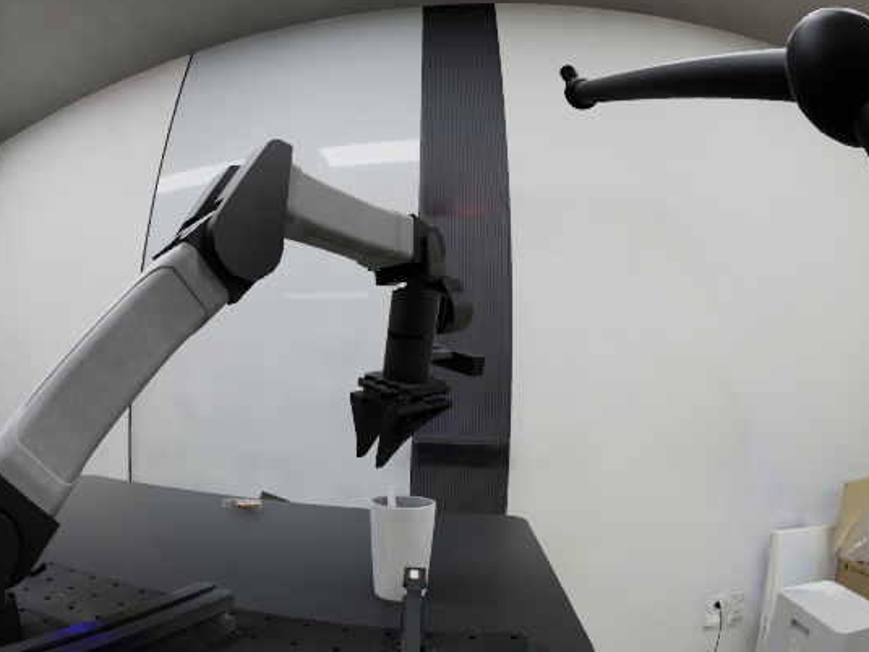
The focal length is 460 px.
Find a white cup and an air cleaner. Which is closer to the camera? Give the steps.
White cup: at (407, 544), depth: about 54.7 cm
Air cleaner: at (817, 625), depth: about 71.0 cm
Compare the depths: 54.7 < 71.0
Closer: white cup
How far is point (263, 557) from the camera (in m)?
0.69
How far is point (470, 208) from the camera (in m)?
1.48
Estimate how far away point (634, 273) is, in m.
1.38
